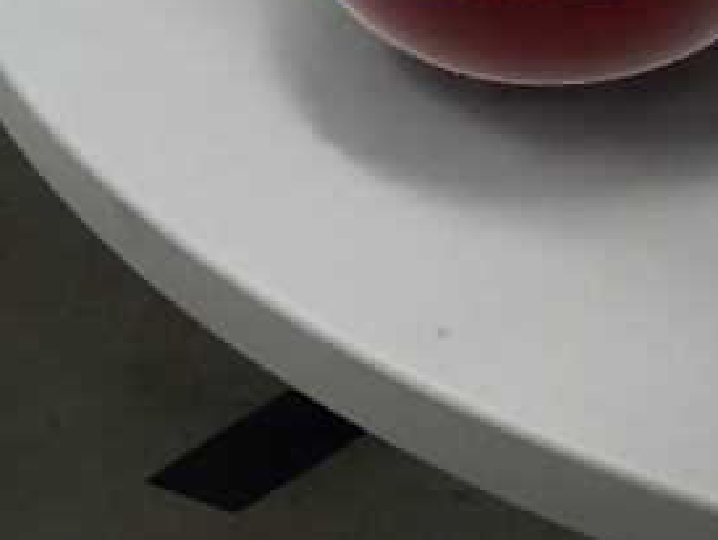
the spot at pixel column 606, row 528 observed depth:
56.6 cm
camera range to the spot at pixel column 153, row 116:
66.9 cm
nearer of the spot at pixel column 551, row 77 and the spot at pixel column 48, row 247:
the spot at pixel column 551, row 77
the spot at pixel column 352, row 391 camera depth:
59.9 cm
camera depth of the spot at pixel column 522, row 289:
60.1 cm
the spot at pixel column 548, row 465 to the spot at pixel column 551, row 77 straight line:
11.7 cm
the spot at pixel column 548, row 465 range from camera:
56.5 cm
